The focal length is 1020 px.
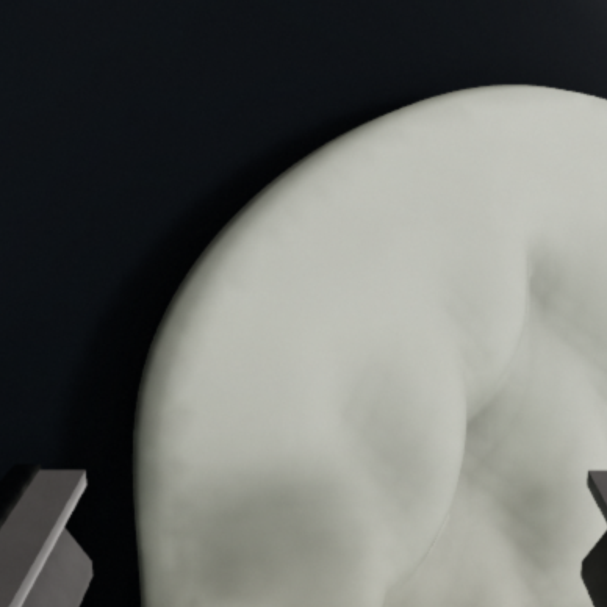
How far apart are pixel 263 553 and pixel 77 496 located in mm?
48

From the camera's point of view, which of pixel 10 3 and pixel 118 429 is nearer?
pixel 10 3

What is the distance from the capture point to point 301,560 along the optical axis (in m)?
0.198

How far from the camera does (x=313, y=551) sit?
0.649 ft

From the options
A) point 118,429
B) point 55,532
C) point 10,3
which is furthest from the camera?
point 118,429

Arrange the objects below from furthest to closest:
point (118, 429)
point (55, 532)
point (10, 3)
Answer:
point (118, 429), point (10, 3), point (55, 532)

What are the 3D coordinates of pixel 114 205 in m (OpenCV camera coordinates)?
(-0.037, -0.019, 0.201)

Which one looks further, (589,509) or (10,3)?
(589,509)

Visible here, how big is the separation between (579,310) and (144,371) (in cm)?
9.5

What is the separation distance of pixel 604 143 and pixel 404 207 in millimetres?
65

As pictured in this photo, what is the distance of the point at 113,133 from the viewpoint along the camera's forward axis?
0.198 meters

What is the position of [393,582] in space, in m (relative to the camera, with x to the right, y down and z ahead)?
(0.018, 0.056, 0.205)

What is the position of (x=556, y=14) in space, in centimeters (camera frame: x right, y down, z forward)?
(6.7, -7.7, 27.0)

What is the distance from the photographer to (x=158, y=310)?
0.693 ft

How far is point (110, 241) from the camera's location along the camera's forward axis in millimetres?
202

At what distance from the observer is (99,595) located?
0.216 meters

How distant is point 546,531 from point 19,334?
0.114 meters

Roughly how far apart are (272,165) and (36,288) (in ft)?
0.191

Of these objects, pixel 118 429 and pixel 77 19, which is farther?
pixel 118 429

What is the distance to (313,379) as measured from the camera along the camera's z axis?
0.195 metres

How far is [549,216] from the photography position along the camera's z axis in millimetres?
225

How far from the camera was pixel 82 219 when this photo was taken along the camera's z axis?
0.197 m

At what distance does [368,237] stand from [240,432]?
0.151 feet
